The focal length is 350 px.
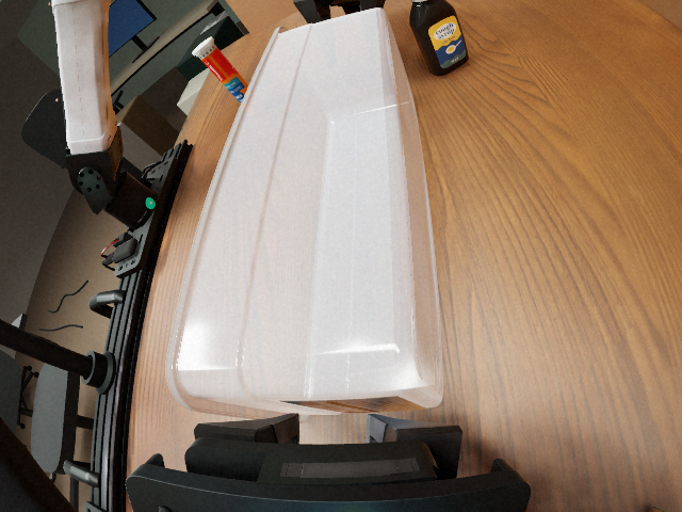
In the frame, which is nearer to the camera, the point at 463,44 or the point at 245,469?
the point at 245,469

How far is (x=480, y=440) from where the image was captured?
0.173 metres

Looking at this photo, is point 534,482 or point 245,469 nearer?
point 245,469

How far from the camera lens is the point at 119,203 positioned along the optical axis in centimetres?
38.8

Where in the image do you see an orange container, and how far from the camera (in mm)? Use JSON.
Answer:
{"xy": [231, 84], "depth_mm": 420}

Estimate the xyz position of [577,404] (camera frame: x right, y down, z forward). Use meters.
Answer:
(0.136, 0.086, 0.155)

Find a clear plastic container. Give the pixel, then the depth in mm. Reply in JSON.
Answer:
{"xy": [353, 290], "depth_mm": 122}

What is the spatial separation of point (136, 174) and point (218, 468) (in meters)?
1.421

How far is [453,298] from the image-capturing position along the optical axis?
223 mm

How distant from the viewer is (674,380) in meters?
0.128

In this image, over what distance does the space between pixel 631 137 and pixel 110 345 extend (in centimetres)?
58.7

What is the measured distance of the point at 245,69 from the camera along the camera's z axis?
606 millimetres

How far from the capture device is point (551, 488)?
13.9 cm

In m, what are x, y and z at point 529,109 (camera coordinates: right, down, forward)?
(0.170, -0.132, 0.262)

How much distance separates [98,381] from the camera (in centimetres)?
31.1

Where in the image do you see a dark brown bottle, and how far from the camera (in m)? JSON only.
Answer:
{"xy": [441, 46], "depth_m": 0.297}

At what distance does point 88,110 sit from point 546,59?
497 mm

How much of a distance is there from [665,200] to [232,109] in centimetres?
58.8

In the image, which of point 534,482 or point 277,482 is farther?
point 534,482

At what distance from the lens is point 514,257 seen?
0.215 meters
